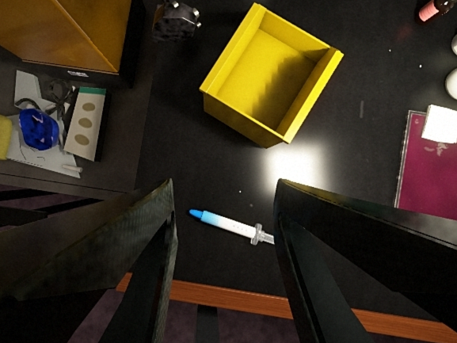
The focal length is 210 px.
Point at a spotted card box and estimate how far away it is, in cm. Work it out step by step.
Pixel: (88, 146)
Opposite edges: (81, 156), (98, 88)
Span in the image = √((98 − 81)² + (156 − 88)²) = 70 px
Real span ≈ 15.8 cm
Depth = focal length × real span / span in the image = 210 × 15.8 / 70 = 47.4 cm
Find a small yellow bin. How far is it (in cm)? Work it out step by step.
Pixel: (257, 97)
Opposite edges: (235, 130), (298, 27)
Span in the image = √((298 − 235)² + (130 − 27)²) = 121 px
Real span ≈ 16.6 cm
Depth = focal length × real span / span in the image = 210 × 16.6 / 121 = 28.8 cm
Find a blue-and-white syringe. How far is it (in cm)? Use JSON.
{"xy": [207, 215], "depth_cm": 29.5}
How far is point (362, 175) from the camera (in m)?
0.311
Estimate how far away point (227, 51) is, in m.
0.243
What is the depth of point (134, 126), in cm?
51.4
